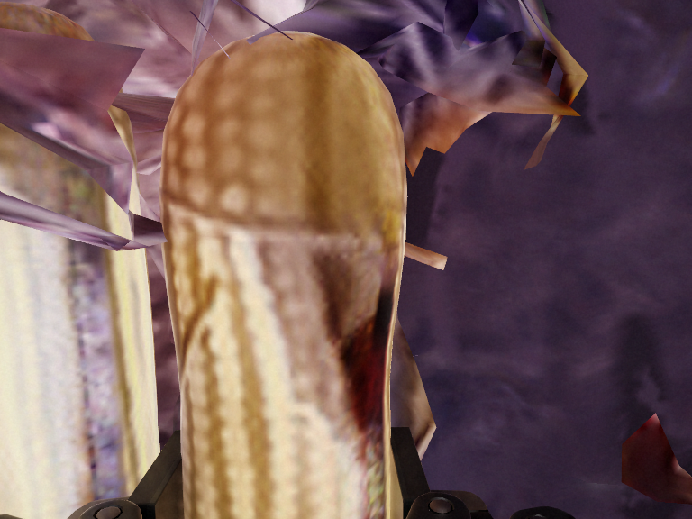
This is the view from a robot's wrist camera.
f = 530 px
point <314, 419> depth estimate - 0.12 metres
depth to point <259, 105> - 0.10 metres
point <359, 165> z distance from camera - 0.11 metres
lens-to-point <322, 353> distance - 0.11 metres
